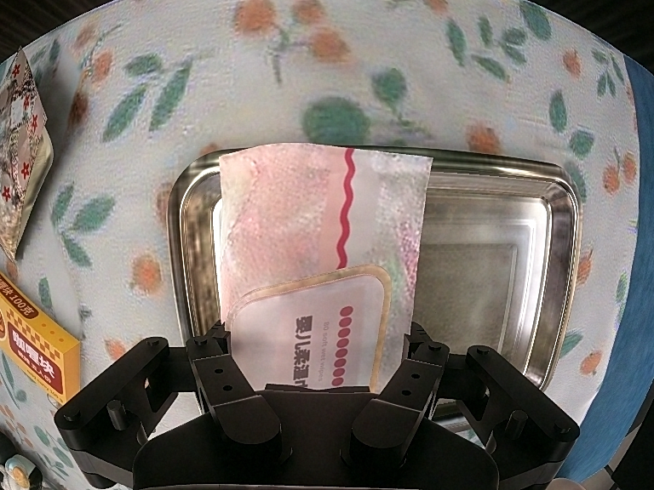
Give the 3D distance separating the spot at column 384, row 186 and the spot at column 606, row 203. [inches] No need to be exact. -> ~8 inches
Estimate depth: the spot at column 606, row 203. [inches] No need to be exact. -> It's roughly 6 inches from the lens.
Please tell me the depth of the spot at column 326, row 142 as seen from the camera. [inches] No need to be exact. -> The depth is 6 inches.
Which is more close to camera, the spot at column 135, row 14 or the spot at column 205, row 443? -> I'd say the spot at column 205, row 443.
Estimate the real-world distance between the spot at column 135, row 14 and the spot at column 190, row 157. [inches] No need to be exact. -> 5 inches or so.
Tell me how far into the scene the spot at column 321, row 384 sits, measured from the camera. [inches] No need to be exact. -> Estimated at 5 inches.
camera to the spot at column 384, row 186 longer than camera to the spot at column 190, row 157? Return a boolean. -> False
